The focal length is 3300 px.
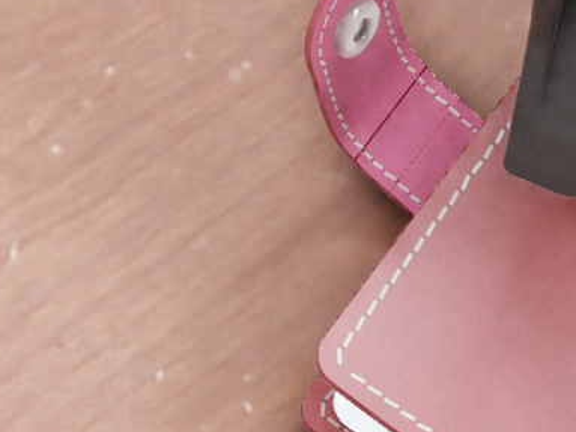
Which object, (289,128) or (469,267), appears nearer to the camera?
(469,267)

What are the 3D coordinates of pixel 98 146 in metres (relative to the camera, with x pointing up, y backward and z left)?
(0.012, -0.577, 0.033)

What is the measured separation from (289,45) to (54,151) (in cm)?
4.5

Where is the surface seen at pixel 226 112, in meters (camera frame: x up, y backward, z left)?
(0.018, -0.577, 0.011)

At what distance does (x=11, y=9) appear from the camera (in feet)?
1.933

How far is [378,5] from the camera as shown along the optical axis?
54.1 centimetres

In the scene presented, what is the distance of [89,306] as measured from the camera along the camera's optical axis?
56.4cm

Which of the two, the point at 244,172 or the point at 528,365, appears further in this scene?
the point at 244,172

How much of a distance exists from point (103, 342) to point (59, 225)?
0.024m

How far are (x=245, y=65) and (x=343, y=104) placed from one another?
0.122 feet

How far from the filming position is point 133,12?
587 millimetres

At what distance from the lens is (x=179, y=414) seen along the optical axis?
1.819 feet

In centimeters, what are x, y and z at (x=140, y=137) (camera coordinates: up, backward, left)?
(1.4, -57.7, 2.6)

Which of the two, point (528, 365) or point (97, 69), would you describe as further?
point (97, 69)

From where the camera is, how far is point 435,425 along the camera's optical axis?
1.689 feet

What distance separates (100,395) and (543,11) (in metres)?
0.129

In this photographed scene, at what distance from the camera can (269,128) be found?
575mm

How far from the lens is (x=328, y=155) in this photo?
0.572 metres

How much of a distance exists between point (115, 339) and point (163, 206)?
0.026m

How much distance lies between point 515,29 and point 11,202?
9.3cm

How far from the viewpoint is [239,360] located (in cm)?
55.8
